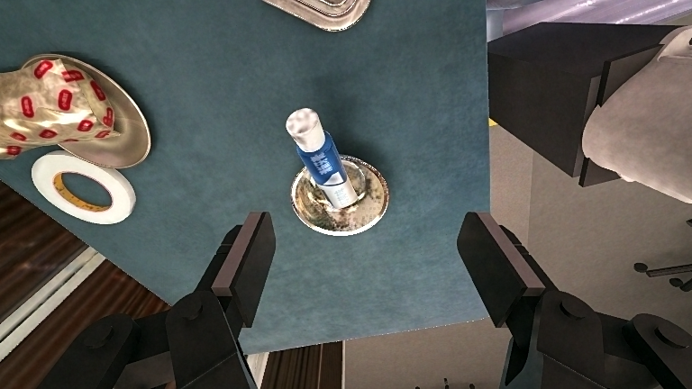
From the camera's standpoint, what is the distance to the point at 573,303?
64mm

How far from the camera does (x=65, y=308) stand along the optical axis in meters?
0.49

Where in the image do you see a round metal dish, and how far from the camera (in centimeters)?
(123,108), 30.1 centimeters

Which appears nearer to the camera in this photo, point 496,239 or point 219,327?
point 219,327

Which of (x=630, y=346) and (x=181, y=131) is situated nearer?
(x=630, y=346)

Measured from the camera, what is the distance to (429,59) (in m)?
0.27

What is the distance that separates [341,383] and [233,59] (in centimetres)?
169.5

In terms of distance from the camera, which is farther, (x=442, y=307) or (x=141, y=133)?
(x=442, y=307)

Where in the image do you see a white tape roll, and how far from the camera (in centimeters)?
(43, 174), 34.4 centimeters

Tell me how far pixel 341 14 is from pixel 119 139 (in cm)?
32.0

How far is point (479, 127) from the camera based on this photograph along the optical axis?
1.026 ft

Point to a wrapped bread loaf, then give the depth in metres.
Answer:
(55, 96), 0.252 metres

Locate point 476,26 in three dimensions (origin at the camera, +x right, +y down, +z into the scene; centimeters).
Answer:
(13.2, -17.0, 25.2)

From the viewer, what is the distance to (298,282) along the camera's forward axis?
50.2 cm

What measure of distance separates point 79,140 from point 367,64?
1.140ft

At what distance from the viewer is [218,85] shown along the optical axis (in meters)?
0.29

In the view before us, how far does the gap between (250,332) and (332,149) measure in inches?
23.49

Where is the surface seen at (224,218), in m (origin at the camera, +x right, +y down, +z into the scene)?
(-0.197, 0.039, 0.404)

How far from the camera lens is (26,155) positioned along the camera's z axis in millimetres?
341

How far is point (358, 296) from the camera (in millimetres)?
530
